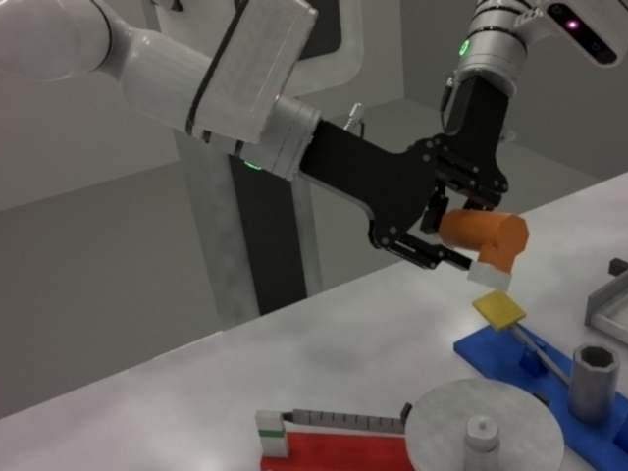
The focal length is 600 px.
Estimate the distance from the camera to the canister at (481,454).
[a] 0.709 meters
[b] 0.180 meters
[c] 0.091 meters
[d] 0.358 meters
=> d
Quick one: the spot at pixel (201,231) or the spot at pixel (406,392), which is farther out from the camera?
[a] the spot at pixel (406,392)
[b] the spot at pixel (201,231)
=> b
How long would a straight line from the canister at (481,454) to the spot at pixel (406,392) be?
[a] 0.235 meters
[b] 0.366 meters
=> a
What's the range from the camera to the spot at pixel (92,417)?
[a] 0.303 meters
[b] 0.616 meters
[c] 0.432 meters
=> b
